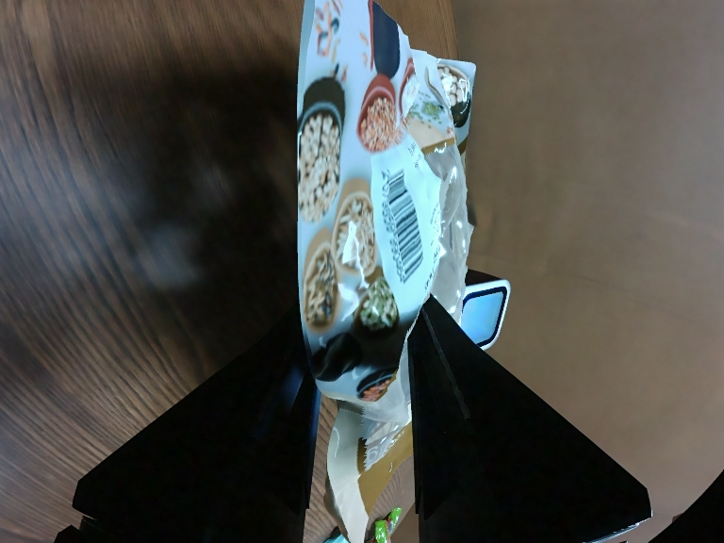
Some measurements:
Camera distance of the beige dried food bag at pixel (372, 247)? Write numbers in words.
Six centimetres
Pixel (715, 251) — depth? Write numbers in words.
Twenty-four centimetres
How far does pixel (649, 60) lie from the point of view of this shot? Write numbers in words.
Twenty centimetres
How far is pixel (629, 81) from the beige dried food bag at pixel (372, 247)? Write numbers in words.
Thirty-six centimetres
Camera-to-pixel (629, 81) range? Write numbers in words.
Twenty-three centimetres
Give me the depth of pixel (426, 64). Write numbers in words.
Eleven centimetres
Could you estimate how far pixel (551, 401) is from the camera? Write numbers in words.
Fifty-seven centimetres
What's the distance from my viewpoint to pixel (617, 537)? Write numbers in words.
Fifty-five centimetres
